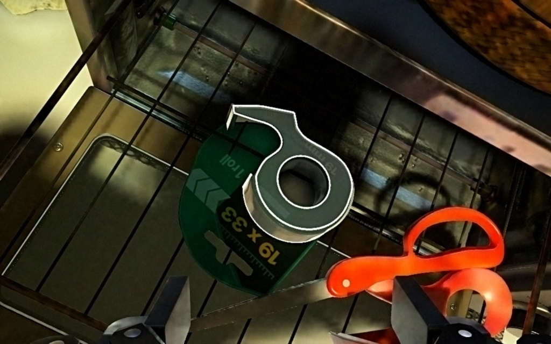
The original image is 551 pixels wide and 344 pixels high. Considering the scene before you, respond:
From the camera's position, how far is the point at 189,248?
0.241m

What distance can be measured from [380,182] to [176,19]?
21.7 cm

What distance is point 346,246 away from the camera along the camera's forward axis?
0.336 m

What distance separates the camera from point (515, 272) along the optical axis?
30.4cm

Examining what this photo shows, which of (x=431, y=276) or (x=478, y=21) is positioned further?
(x=431, y=276)

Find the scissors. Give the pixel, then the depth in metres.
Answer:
(466, 271), 0.266 metres

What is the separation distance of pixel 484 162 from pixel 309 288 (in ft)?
0.522

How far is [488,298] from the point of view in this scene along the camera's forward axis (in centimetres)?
26.9

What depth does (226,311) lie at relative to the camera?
0.235 m

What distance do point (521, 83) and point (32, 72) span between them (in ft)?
1.315

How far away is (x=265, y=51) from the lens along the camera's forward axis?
38.1cm

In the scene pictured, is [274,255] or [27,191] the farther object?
[27,191]

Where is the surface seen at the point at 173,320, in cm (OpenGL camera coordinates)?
(-3.3, -4.8, -13.8)

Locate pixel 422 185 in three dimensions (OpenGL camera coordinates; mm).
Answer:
(130, -12, -376)

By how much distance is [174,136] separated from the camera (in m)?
0.331

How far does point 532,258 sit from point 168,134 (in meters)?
0.275

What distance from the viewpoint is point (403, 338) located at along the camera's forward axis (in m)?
0.151

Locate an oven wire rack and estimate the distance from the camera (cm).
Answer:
(21, 291), 21.9 cm

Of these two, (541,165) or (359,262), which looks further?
(359,262)
